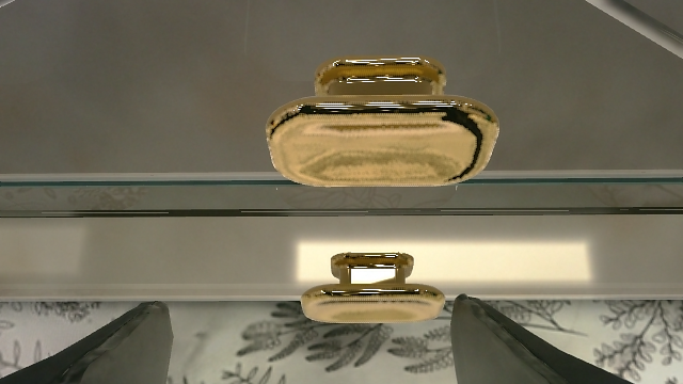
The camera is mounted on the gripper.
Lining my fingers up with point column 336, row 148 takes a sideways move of 0.6 cm to the right.
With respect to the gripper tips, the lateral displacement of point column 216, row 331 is 3.5 cm to the left.
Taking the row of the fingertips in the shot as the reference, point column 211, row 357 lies below it.
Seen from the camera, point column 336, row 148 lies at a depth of 12.2 cm.
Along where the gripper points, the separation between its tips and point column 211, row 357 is 3.6 cm.
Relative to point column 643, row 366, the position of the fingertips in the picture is higher.
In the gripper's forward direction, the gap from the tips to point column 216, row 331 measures 4.4 cm.
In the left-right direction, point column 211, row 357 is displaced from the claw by 3.6 cm to the left.
